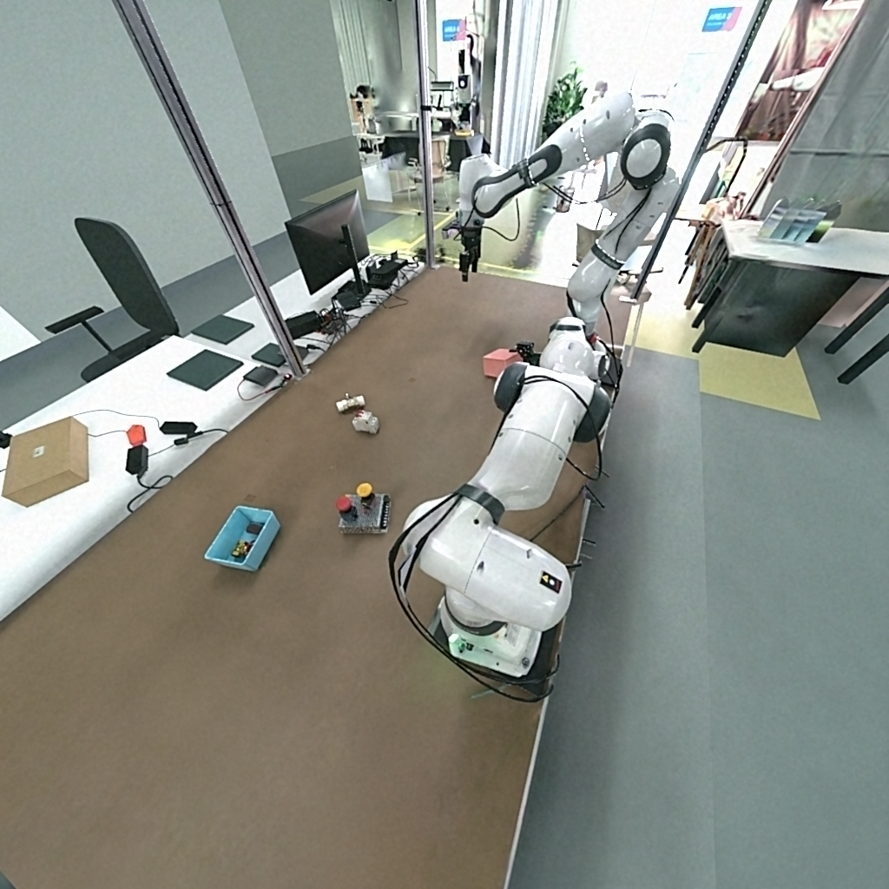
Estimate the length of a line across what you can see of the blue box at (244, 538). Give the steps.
Real size: about 12.3 cm
Edges: (223, 527), (267, 550)
Size in pixels = sqrt((267 - 223)^2 + (550 - 527)^2) = 50 px
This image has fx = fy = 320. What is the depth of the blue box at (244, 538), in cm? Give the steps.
Depth = focal length * real size / size in pixels = 320 * 12.3 / 50 = 78.7 cm
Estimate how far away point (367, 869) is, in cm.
51.5
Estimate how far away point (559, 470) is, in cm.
47.6
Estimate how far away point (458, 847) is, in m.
0.53
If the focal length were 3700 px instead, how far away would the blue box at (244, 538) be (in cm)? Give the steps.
Depth = focal length * real size / size in pixels = 3700 * 12.3 / 50 = 910.2 cm
